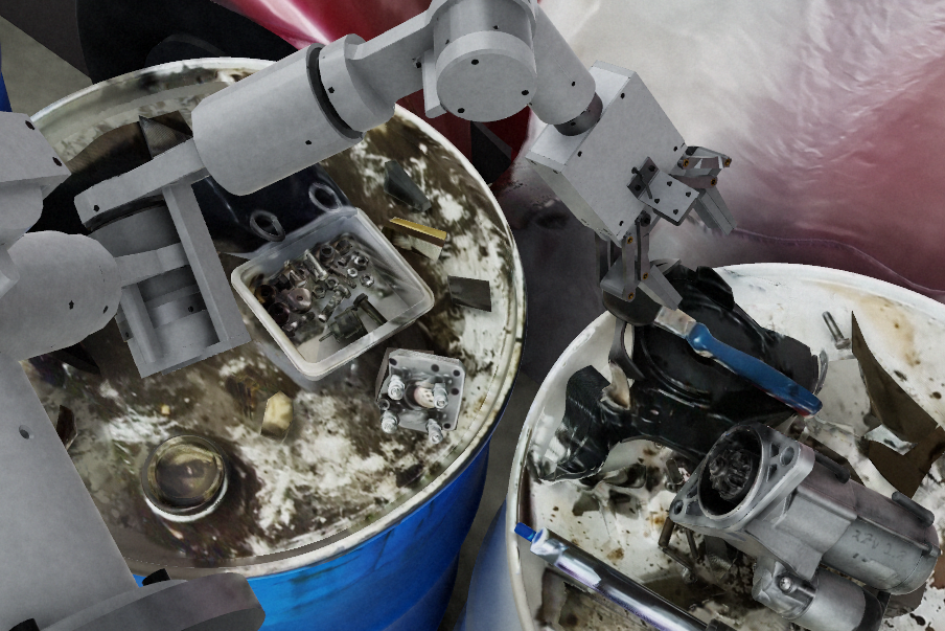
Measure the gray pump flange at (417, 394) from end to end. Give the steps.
Physical size ≈ 7.4 cm
Opposite edges: (411, 431), (425, 350)
Size in the image = √((425 - 411)² + (431 - 350)²) = 82 px
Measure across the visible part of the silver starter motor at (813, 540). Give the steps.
Physical size ≈ 19.8 cm
Opposite edges: (688, 477), (912, 591)
Size in the image = √((912 - 688)² + (591 - 477)²) = 251 px
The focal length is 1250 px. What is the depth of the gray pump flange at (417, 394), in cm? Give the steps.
Distance from the camera = focal length · physical size / size in the image = 1250 · 7.4 / 82 = 112.8 cm
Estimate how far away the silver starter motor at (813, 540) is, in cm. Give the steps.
Distance from the camera = focal length · physical size / size in the image = 1250 · 19.8 / 251 = 98.6 cm
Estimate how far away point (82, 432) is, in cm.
112.8
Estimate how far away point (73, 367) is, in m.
1.16
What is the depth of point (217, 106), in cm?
82.4
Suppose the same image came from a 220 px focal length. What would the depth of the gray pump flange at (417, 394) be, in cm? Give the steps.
Distance from the camera = focal length · physical size / size in the image = 220 · 7.4 / 82 = 19.9 cm
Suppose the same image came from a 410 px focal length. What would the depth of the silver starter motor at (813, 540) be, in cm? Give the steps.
Distance from the camera = focal length · physical size / size in the image = 410 · 19.8 / 251 = 32.3 cm
